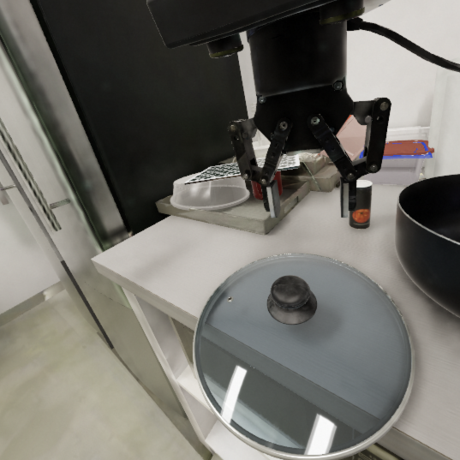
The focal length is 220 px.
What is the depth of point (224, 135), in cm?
91.6
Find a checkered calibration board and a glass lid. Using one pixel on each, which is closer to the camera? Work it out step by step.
Checkered calibration board: at (214, 174), depth ~ 61.3 cm
Glass lid: at (337, 357), depth ~ 20.9 cm
Compare the depths: 20.9 < 61.3
Answer: glass lid
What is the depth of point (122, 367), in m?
1.201
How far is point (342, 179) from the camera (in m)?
0.212
